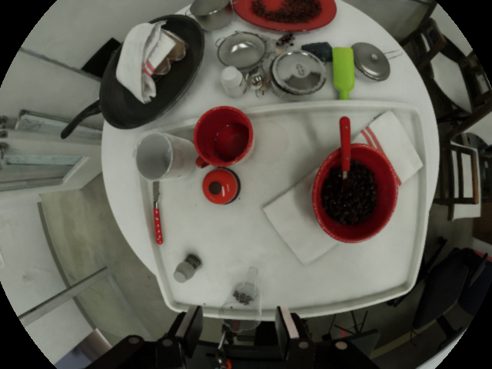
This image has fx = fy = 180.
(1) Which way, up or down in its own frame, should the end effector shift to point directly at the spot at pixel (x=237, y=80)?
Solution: up
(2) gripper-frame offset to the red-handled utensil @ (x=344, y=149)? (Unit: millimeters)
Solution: right: 151; up: 145; forward: 128
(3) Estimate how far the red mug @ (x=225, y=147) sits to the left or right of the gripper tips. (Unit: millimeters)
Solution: left: 33
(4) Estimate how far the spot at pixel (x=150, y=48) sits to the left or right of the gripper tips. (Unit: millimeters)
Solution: left: 184
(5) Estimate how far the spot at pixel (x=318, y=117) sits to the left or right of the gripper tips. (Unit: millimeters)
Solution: right: 141
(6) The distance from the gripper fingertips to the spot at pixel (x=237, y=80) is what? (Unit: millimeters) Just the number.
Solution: 315
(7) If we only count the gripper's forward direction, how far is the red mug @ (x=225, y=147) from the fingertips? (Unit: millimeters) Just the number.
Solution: 224
